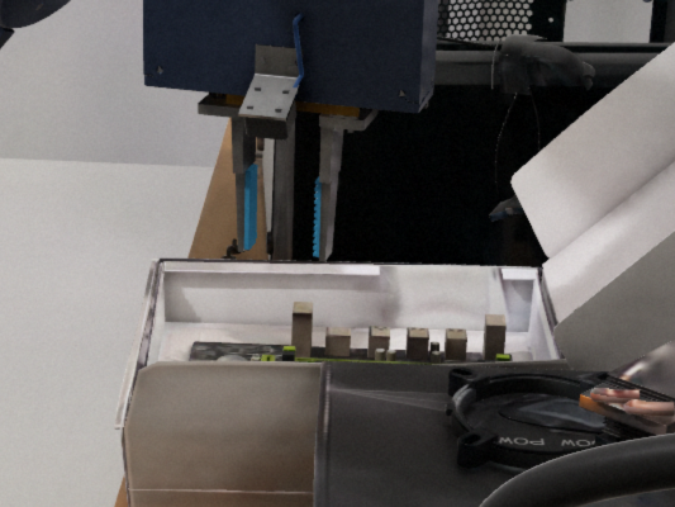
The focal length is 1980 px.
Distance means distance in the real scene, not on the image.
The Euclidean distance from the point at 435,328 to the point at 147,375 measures 1 ft.
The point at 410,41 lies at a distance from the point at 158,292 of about 1 ft.
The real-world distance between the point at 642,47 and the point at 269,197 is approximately 1 ft.
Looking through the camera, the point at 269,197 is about 5 ft away.
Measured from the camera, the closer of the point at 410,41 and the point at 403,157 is the point at 410,41.
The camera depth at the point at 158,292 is 4 ft.
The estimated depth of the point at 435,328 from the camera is 4 ft.
